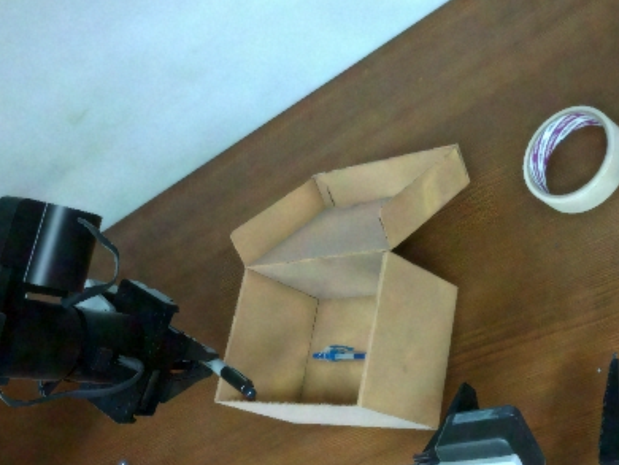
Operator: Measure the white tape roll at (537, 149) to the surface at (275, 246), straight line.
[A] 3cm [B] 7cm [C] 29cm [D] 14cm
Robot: C
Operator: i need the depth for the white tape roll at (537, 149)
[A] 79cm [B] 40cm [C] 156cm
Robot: A
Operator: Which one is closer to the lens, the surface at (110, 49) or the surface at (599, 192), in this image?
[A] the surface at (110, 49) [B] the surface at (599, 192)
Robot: B
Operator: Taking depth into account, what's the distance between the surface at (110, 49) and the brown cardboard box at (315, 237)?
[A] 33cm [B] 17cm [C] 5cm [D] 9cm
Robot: A
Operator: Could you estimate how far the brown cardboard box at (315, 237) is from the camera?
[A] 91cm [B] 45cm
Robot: A
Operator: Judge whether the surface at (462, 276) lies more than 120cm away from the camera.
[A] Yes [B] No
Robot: B
